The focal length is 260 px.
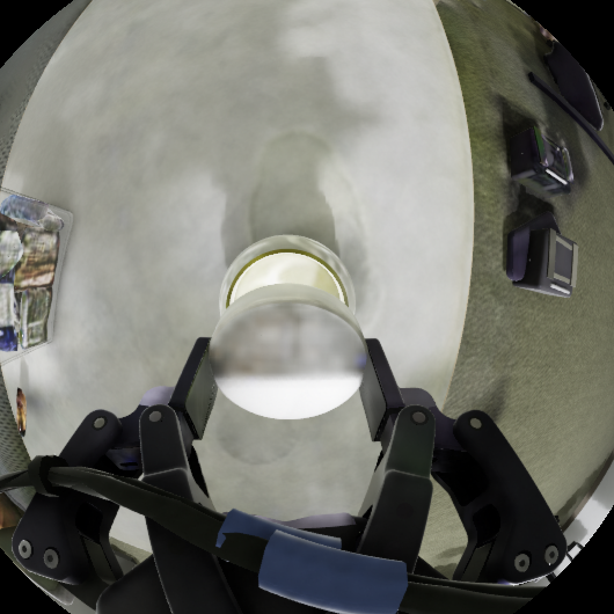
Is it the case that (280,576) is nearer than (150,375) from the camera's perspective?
Yes

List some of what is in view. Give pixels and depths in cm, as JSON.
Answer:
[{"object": "clear storage bin", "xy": [19, 273], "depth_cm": 10.9}, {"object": "round jar lid", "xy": [285, 373], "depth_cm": 9.8}]

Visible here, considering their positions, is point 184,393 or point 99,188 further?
point 99,188

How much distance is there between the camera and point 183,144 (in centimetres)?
16.1

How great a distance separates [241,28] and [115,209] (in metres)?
0.218

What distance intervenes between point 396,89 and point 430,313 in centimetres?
20.0

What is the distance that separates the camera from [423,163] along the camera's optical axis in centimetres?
17.7

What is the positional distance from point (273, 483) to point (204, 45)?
43.1cm

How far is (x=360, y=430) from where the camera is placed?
20.5 cm

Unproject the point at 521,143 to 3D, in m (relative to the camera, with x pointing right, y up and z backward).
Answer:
(0.730, 0.543, -0.535)

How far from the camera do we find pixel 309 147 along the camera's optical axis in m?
0.170

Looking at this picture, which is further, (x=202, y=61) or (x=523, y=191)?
(x=523, y=191)

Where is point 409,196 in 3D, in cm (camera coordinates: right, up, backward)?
(8.1, 8.6, -18.0)

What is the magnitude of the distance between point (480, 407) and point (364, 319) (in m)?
0.854

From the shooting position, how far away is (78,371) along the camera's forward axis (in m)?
0.179

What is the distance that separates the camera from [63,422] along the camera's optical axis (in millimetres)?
186

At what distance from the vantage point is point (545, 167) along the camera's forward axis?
0.491 metres

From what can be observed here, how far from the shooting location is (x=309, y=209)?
0.580 feet
